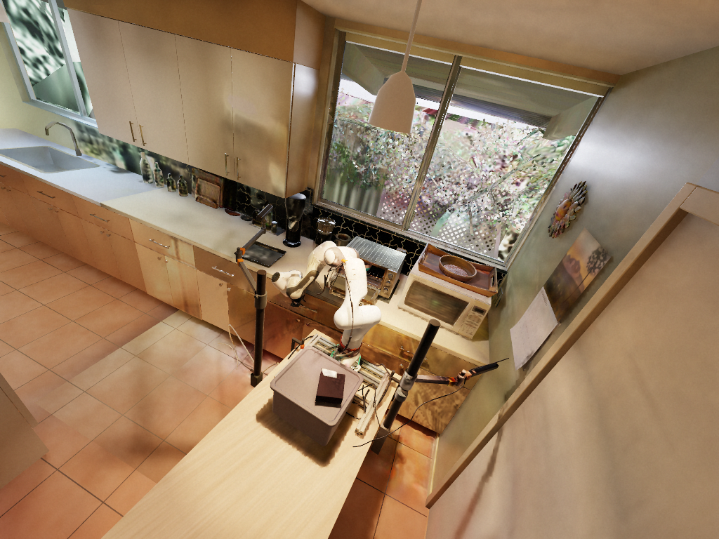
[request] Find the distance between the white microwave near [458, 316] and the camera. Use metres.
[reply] 1.78m
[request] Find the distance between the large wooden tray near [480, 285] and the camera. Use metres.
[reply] 1.84m
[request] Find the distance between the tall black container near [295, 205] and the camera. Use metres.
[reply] 2.15m
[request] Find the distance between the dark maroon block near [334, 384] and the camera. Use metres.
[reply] 1.26m
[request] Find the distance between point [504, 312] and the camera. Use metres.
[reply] 1.79m
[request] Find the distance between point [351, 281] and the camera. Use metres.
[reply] 1.41m
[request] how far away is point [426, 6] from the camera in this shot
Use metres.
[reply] 1.12m
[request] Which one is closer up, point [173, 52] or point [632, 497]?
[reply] point [632, 497]
